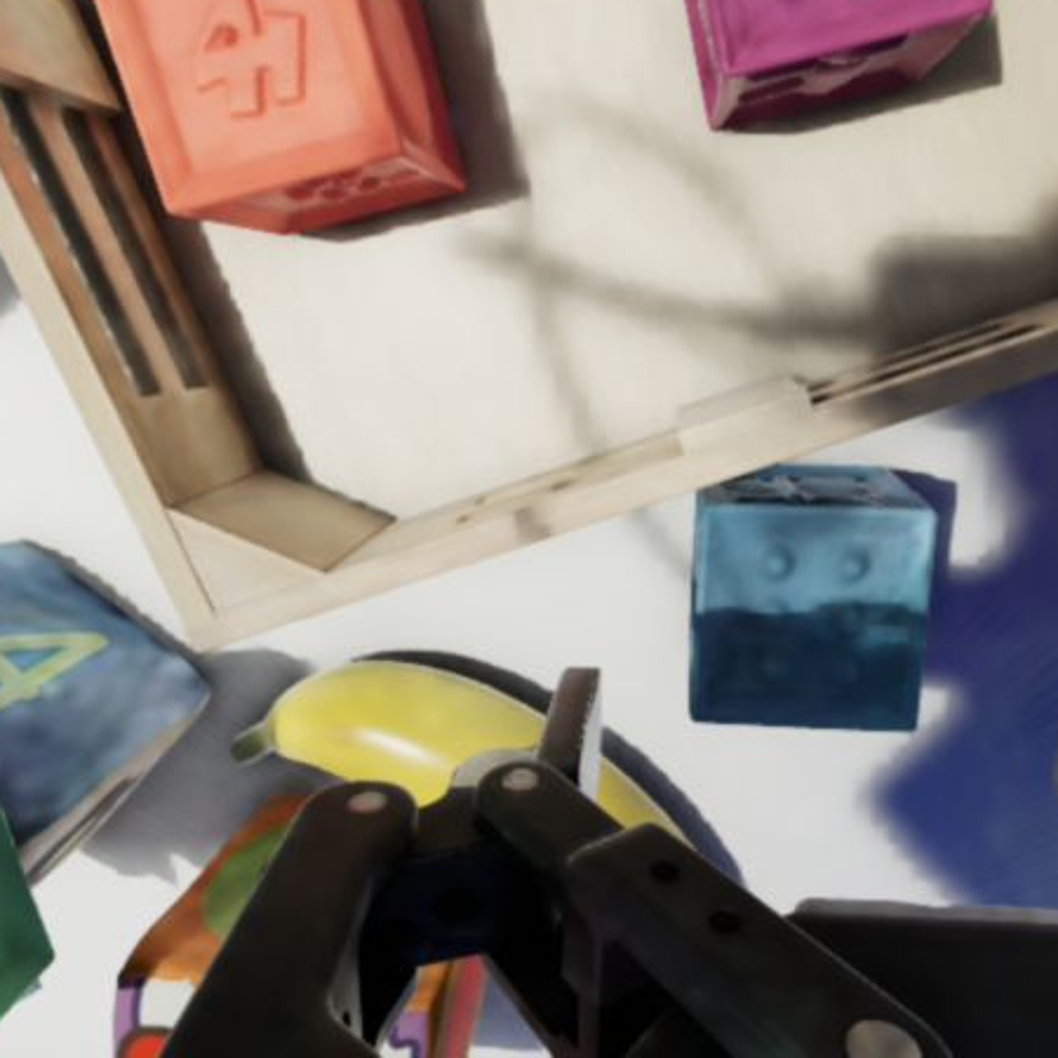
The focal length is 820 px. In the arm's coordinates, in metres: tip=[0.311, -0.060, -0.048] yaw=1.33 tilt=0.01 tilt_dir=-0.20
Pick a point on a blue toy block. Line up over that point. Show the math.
Blue toy block: at (835, 643)
Spot straight below the gripper: (795, 639)
Offset right in the image ≈ 0.009 m
Offset up in the image ≈ -0.001 m
Image right, in the arm's axes = (cos(yaw), sin(yaw)) = (cos(1.33), sin(1.33)) = (0.238, 0.971)
Image up, in the arm's axes = (-sin(yaw), cos(yaw)) = (-0.971, 0.238)
Move = offset right × image right + offset up × image up = 0.009 × (0.238, 0.971) + (-0.001) × (-0.971, 0.238) = (0.003, 0.009) m
New position = tip + move = (0.311, -0.060) + (0.003, 0.009) = (0.314, -0.051) m
Distance to move = √(0.003² + 0.009²) = 0.009 m
Lined up already (within 0.02 m)? 0.009 < 0.02, so yes
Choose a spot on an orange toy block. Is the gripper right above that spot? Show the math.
Orange toy block: at (306, 59)
Spot straight below the gripper: (795, 639)
Offset right in the image ≈ -0.106 m
Offset up in the image ≈ 0.123 m
Image right, in the arm's axes = (cos(yaw), sin(yaw)) = (cos(1.33), sin(1.33)) = (0.238, 0.971)
Image up, in the arm's axes = (-sin(yaw), cos(yaw)) = (-0.971, 0.238)
Move = offset right × image right + offset up × image up = -0.106 × (0.238, 0.971) + 0.123 × (-0.971, 0.238) = (-0.145, -0.074) m
New position = tip + move = (0.311, -0.060) + (-0.145, -0.074) = (0.166, -0.134) m
Distance to move = √((-0.145)² + (-0.074)²) = 0.163 m
Lined up (within 0.02 m)? 0.163 ≥ 0.02, so no
